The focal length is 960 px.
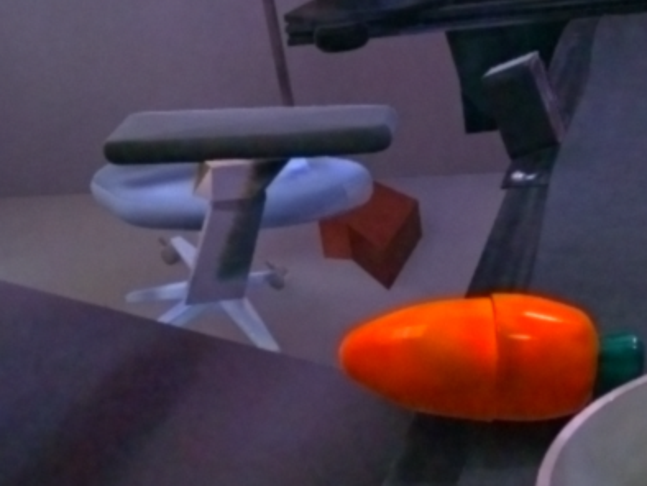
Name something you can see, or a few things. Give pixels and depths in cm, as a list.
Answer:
- orange toy carrot [534,342]: 25.6 cm

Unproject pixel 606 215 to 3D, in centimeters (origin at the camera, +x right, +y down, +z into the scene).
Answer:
(12.2, -1.2, 41.1)

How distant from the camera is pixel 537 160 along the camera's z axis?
1.635 ft

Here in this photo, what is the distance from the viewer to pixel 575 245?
0.386m

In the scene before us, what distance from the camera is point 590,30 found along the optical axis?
31.85 inches

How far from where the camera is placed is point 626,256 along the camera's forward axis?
36.8cm

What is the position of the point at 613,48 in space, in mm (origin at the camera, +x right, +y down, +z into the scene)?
(219, -147, 725)

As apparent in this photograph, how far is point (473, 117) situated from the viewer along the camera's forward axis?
1.153 meters

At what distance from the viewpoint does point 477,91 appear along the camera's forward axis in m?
1.142

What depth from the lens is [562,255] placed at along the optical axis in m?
0.378

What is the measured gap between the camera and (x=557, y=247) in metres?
0.385
